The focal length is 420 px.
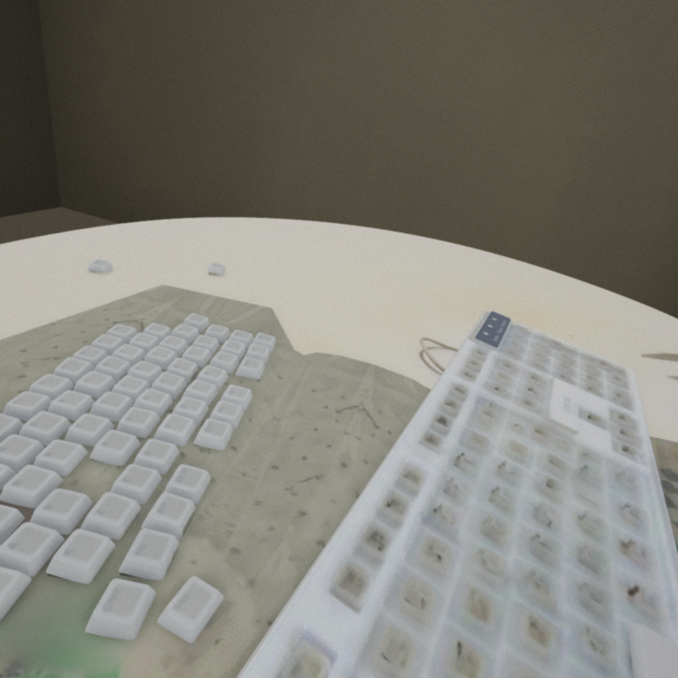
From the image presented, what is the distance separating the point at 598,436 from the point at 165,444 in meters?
0.24

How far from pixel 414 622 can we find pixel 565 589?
6.6 cm

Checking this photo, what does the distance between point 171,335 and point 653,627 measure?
0.29 meters

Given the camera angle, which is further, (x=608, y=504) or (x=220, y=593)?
(x=608, y=504)

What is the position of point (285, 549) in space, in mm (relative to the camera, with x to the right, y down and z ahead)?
(-21, 85, 168)

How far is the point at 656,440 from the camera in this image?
0.28 meters

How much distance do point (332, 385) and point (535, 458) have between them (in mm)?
127

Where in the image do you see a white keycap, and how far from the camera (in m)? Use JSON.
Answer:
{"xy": [195, 611], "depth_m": 0.138}

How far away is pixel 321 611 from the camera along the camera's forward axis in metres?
0.13

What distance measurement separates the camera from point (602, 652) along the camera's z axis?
142 millimetres

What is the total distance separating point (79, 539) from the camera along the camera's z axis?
0.15 meters

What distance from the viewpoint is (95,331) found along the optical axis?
29.1 cm

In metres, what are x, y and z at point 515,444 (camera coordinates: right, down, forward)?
(0.095, 0.057, 0.225)

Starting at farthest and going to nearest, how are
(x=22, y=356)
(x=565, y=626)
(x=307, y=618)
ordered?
(x=22, y=356), (x=565, y=626), (x=307, y=618)

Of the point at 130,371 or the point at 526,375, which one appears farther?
the point at 526,375

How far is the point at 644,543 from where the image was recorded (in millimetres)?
185

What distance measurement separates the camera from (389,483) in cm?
17.8

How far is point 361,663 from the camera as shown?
12.1 centimetres
